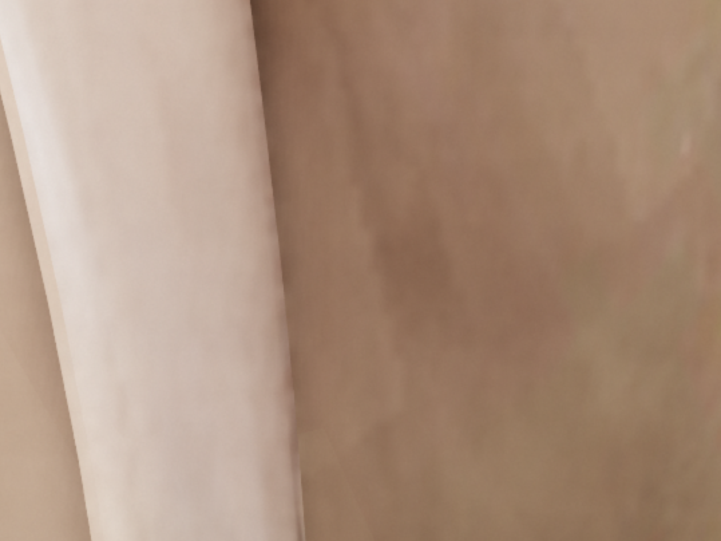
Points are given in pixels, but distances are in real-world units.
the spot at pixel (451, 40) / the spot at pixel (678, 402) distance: 4.4 centimeters.
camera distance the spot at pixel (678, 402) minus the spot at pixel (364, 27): 3.0 centimeters.
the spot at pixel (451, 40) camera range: 11.0 centimeters.
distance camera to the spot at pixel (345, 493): 11.8 centimeters.
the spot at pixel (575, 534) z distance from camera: 13.4 centimeters.
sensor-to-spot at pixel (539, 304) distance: 12.3 centimeters.
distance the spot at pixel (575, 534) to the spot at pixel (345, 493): 2.7 centimeters.
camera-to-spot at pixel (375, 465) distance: 11.8 centimeters.
